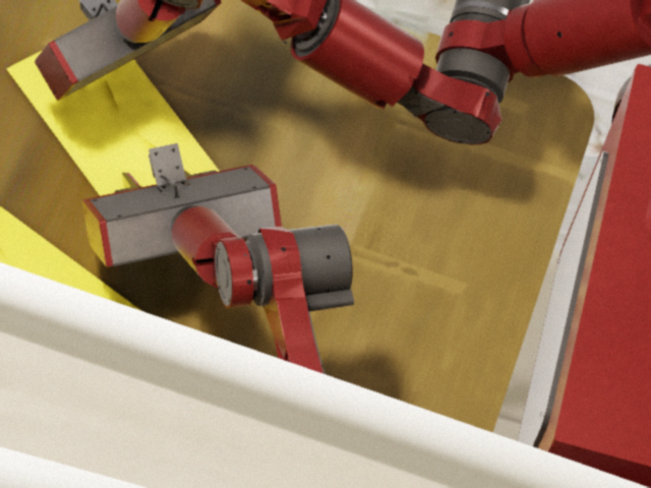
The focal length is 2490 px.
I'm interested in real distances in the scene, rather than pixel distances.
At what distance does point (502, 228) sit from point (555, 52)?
0.845 feet

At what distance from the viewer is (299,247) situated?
6.643ft

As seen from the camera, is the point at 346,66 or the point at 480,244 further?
the point at 480,244

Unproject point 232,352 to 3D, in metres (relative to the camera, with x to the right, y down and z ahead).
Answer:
(-0.033, 0.039, 0.893)

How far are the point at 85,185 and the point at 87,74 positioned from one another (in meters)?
0.163

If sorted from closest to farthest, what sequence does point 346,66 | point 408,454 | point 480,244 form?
point 408,454 → point 346,66 → point 480,244

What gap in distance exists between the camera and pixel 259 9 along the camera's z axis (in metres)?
2.146

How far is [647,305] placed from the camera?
164.6 centimetres

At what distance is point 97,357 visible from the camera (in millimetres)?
893

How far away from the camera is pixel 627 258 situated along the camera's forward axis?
1662 millimetres

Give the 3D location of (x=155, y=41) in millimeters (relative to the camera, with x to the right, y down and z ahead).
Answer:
(-153, -183, 2239)

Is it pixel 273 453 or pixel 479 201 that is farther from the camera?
pixel 479 201

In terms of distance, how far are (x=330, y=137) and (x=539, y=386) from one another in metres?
0.673

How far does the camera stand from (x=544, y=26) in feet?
7.069

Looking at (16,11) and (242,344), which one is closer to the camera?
(242,344)

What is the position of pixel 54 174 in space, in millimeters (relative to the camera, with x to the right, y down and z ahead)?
(-255, -65, 2334)

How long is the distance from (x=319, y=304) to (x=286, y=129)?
0.390 meters

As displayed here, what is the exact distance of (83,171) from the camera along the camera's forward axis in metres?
2.336

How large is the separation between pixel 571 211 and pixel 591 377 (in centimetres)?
108.5

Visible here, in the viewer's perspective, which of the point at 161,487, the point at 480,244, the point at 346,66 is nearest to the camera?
the point at 161,487

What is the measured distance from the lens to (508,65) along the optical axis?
7.347ft

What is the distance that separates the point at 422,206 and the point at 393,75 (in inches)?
9.04

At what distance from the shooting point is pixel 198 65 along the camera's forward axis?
2.412 metres
